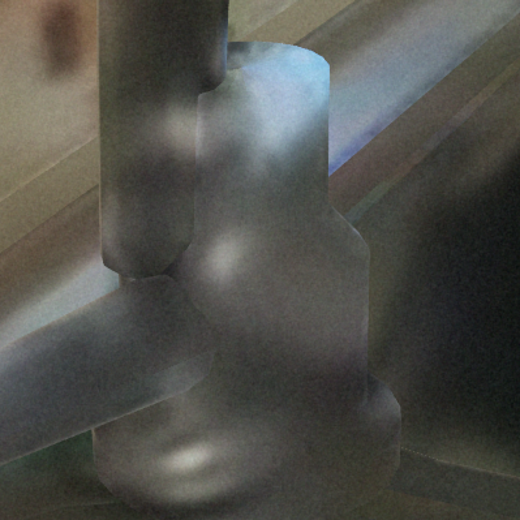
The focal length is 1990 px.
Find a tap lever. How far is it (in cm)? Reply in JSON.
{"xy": [42, 392], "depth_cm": 29.6}
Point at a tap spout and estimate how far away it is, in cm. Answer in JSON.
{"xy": [142, 239], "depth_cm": 31.8}
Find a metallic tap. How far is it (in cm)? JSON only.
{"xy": [267, 267], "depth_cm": 31.5}
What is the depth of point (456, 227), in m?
0.489
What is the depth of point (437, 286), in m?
0.483
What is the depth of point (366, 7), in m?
0.551
